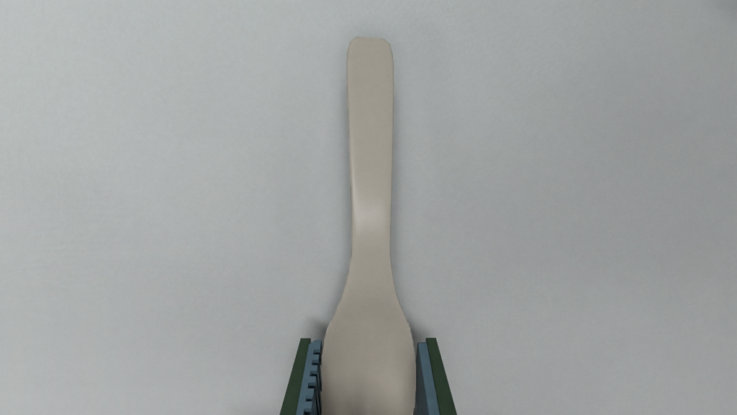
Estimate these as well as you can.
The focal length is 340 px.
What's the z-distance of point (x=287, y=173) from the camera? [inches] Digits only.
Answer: 6.1
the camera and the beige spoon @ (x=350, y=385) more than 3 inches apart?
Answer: yes
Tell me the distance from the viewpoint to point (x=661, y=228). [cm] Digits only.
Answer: 16.1
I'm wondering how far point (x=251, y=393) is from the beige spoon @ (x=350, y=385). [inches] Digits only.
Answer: 2.3
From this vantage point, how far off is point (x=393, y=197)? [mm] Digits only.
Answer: 157
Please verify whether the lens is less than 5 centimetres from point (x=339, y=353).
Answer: no
